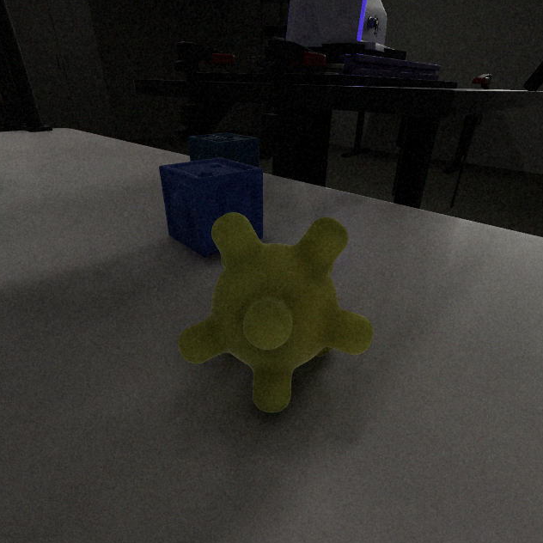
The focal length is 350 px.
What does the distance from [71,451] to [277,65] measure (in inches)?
18.11

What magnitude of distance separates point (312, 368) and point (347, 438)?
37 millimetres

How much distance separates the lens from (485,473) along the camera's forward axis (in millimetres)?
109

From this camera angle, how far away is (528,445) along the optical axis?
0.386 feet

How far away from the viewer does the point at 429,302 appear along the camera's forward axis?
0.20 meters

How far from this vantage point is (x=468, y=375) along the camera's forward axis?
148mm

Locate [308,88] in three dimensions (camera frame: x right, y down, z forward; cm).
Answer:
(4.6, -22.9, 45.8)

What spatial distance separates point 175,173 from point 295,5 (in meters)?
0.51

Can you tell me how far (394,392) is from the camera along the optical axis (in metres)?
0.14

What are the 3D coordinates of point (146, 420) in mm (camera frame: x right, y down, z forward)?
(-46, 55, 128)

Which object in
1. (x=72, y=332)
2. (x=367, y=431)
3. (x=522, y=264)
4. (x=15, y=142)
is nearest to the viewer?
(x=367, y=431)

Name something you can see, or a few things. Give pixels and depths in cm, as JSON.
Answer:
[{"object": "yellow spiky toy", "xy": [274, 289], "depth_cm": 11.4}]

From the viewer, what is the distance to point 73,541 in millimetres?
93

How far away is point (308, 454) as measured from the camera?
11.5 cm

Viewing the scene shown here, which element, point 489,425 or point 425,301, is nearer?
point 489,425

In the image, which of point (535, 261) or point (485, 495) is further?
point (535, 261)

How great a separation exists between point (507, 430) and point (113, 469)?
0.450 feet

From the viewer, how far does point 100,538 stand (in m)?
0.09
